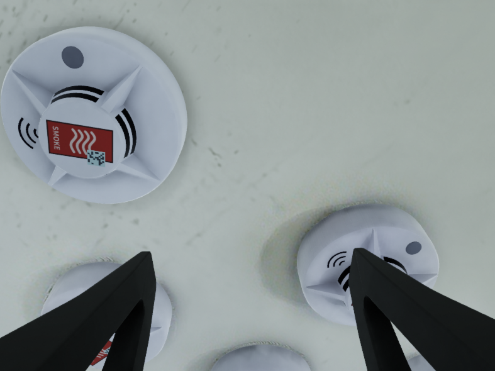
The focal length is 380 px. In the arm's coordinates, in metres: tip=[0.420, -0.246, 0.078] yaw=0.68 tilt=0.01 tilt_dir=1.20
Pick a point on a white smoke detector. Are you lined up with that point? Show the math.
White smoke detector: pixel (78, 129)
Going straight down, the gripper lands at: (245, 122)
Gap right in the image: about -0.082 m
Gap up in the image: about 0.015 m
Image right, in the arm's axes = (cos(yaw), sin(yaw)) = (cos(0.68), sin(0.68)) = (0.778, 0.629)
Image up, in the arm's axes = (-sin(yaw), cos(yaw)) = (-0.629, 0.778)
Move = gap right * image right + gap up * image up = -0.082 * (0.778, 0.629) + 0.015 * (-0.629, 0.778) = (-0.073, -0.040) m
New position = tip + move = (0.420, -0.246) + (-0.073, -0.040) = (0.347, -0.286) m
Distance to move = sqrt((-0.073)^2 + (-0.040)^2) = 0.083 m
Lined up (within 0.02 m)? 0.083 >= 0.02, so no
